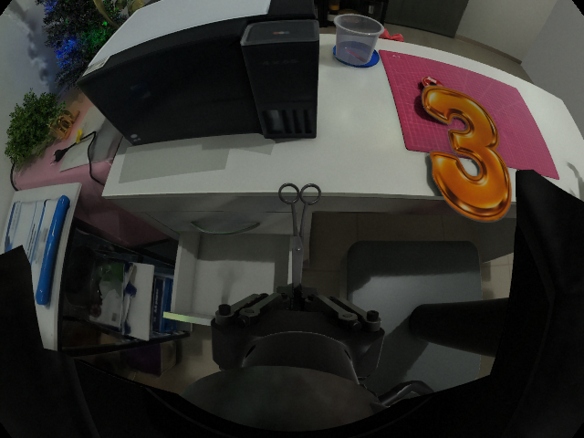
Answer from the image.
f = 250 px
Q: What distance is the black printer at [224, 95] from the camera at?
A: Roughly 0.298 meters.
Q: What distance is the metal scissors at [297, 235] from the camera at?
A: Roughly 0.259 meters.
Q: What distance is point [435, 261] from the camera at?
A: Roughly 0.781 meters.
